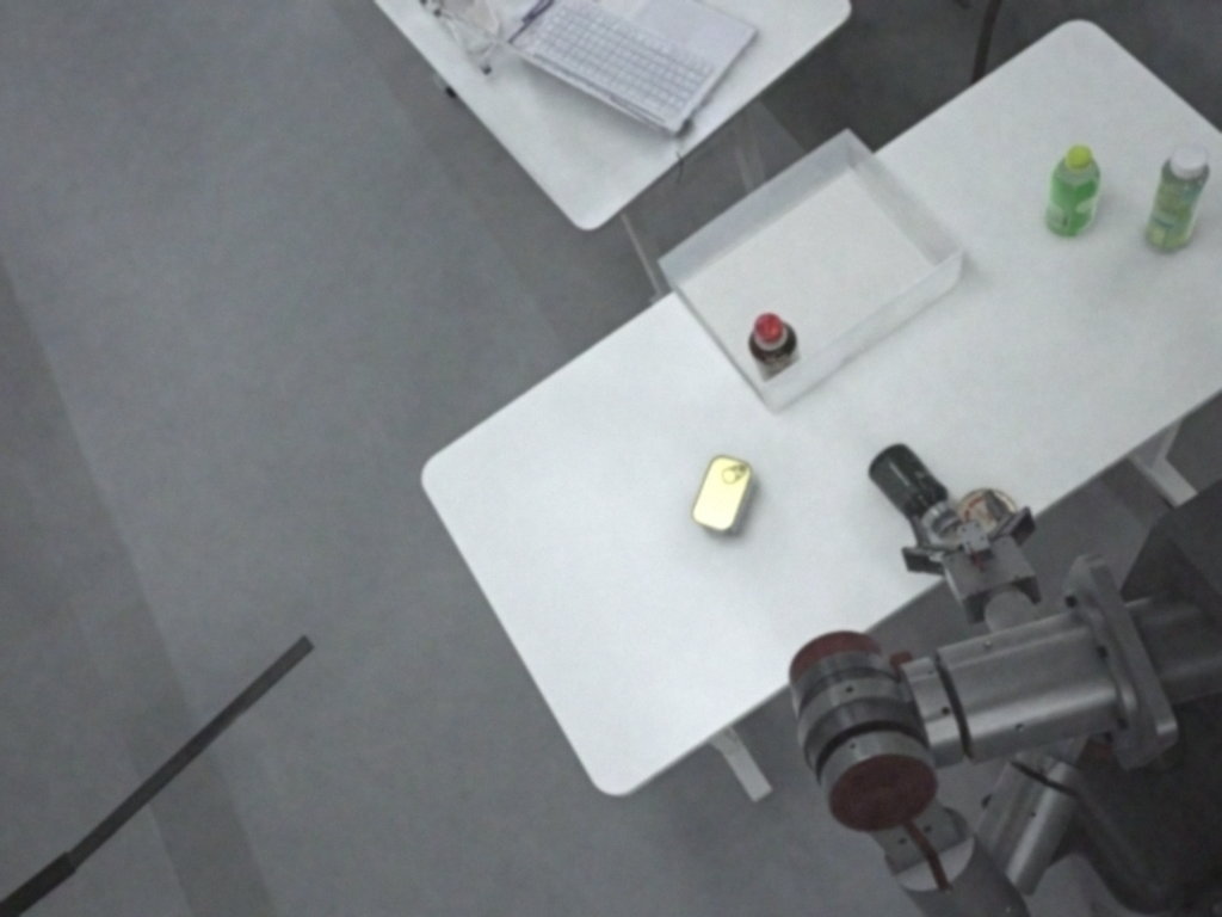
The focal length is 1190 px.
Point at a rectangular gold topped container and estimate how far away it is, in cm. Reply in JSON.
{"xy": [724, 500], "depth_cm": 158.2}
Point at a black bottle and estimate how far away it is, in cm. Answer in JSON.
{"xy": [901, 486], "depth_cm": 150.8}
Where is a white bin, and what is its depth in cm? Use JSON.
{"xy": [869, 251], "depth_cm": 170.7}
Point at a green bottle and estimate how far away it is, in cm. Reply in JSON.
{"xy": [1067, 190], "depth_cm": 154.3}
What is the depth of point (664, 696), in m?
1.558
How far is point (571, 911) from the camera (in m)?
2.265
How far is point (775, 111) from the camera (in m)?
2.775
